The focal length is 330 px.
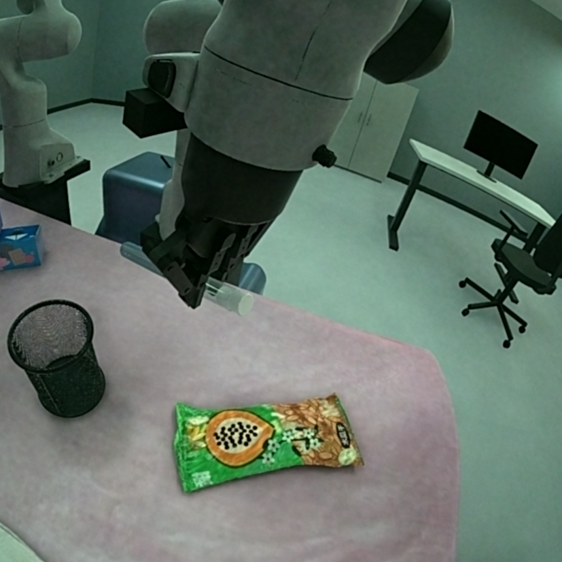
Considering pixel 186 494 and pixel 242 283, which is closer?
pixel 186 494

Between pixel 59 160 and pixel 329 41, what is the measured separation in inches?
30.73

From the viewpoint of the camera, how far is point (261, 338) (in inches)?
17.52

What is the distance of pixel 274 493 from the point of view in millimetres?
285

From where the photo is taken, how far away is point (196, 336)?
1.374 ft

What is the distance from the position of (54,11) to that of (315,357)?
818 millimetres

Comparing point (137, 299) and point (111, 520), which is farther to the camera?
point (137, 299)

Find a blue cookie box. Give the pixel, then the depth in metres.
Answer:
[26, 239], 0.395 metres

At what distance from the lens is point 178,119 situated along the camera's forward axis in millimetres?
198

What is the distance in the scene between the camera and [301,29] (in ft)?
0.36

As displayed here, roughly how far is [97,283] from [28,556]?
37.7cm

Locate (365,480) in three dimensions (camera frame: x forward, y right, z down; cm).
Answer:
(31.4, 9.6, 22.1)

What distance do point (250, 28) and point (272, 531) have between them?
0.37 meters

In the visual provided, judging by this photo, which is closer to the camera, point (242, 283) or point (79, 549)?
point (79, 549)

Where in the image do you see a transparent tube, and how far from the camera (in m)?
(221, 291), 0.276 m

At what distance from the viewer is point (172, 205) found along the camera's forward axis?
488 millimetres

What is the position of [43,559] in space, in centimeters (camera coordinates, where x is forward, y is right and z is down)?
(16.2, -20.8, 24.7)

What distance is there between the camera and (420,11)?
15.7 cm

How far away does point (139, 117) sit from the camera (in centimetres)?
17.6
